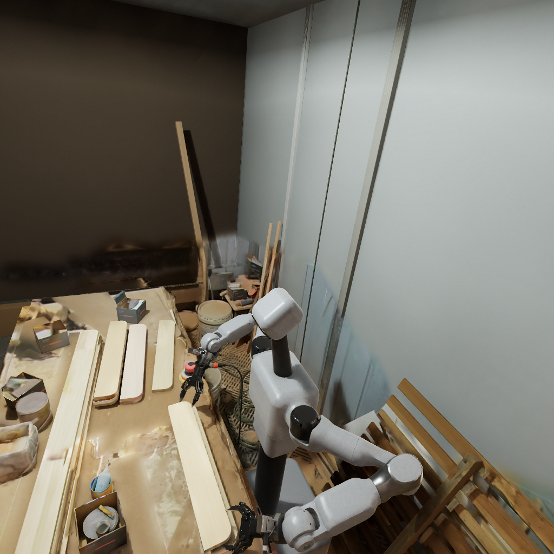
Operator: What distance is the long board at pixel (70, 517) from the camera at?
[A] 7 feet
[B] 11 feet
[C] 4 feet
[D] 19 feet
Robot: C
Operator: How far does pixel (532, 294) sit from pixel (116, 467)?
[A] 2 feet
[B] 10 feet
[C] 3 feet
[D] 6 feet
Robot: D
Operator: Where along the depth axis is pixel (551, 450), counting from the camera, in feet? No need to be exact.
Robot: 4 feet.
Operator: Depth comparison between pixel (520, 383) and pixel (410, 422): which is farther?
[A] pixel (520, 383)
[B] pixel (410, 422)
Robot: B
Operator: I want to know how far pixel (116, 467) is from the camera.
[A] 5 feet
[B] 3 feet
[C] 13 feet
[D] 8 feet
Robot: A
